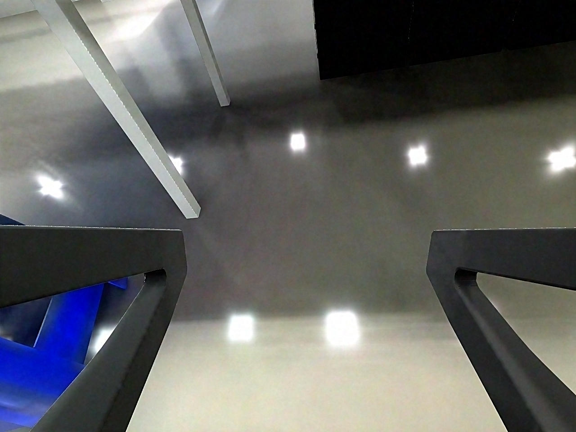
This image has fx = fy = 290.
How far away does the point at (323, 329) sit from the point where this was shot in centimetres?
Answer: 61.8 cm
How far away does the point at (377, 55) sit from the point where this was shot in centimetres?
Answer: 120.3 cm
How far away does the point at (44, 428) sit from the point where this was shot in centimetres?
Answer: 5.1 cm
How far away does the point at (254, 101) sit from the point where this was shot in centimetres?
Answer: 127.4 cm
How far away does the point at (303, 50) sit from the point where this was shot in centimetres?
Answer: 151.5 cm
